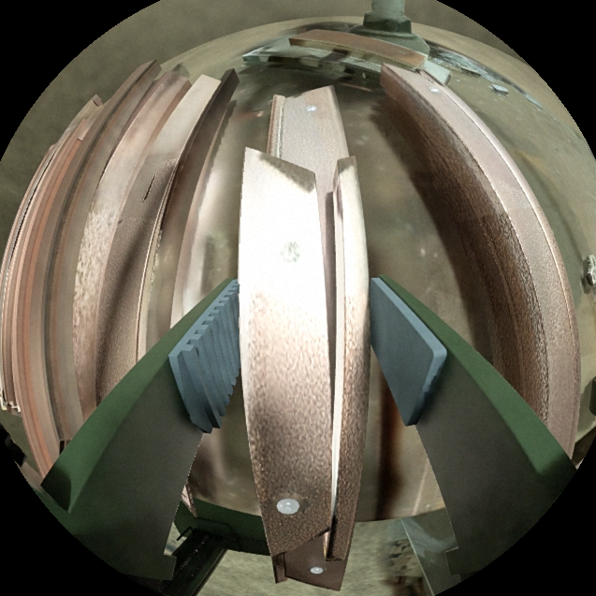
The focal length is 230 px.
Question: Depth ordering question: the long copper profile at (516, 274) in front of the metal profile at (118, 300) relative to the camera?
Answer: yes

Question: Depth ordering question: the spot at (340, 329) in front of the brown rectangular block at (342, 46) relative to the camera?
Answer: yes

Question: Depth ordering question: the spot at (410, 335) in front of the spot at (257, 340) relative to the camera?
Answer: yes

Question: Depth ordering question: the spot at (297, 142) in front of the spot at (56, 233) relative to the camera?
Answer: no

